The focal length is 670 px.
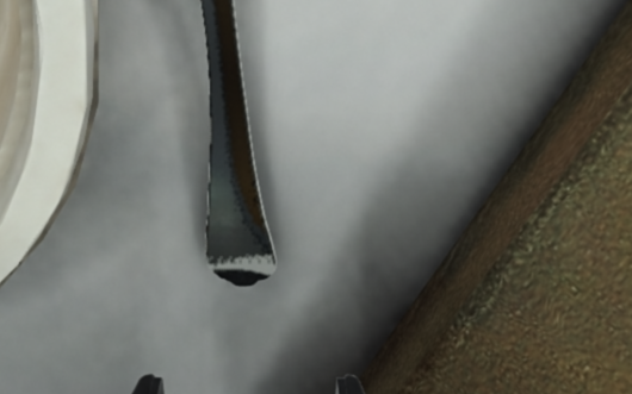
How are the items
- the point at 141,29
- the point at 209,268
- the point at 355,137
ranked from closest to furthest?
the point at 141,29 → the point at 355,137 → the point at 209,268

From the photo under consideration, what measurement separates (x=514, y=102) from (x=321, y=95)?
4.9cm

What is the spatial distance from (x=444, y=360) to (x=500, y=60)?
7.3 centimetres

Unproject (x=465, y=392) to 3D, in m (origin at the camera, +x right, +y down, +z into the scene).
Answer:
(0.032, 0.042, 0.146)

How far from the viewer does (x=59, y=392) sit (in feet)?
0.72

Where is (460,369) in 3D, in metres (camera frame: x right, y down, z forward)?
(0.031, 0.037, 0.146)

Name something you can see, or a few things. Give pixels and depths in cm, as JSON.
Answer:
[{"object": "metal utensil", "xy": [241, 241], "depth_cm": 17.8}]

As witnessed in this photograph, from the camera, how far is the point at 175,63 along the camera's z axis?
6.25 inches

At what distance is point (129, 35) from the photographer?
15.4 centimetres

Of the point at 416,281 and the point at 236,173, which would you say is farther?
the point at 416,281

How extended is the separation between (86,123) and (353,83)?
0.266ft

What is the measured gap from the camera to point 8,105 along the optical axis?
0.11 metres

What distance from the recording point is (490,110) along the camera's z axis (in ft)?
0.56

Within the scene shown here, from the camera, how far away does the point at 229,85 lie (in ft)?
0.44

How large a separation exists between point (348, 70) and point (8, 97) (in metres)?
0.08

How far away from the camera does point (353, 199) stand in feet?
0.60

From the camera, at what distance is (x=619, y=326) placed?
0.12 metres

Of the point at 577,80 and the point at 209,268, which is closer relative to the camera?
the point at 577,80
